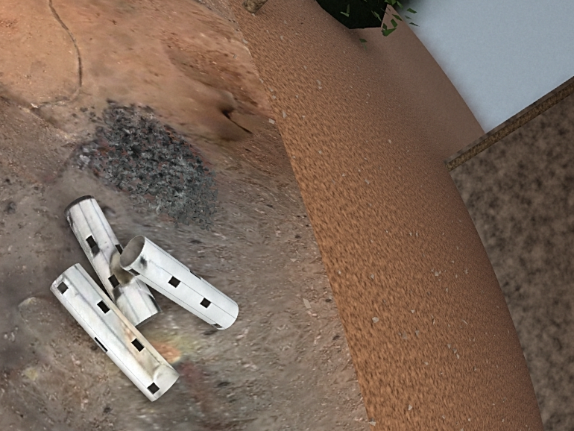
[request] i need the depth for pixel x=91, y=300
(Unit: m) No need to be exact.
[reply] Roughly 0.54 metres.
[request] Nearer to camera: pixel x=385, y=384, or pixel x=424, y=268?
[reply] I'd say pixel x=385, y=384.
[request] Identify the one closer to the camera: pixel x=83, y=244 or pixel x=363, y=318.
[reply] Looks like pixel x=83, y=244.
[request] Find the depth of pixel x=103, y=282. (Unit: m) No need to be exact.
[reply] It's about 0.61 metres away.
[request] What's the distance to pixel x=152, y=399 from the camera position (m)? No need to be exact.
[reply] 0.54 metres, roughly.
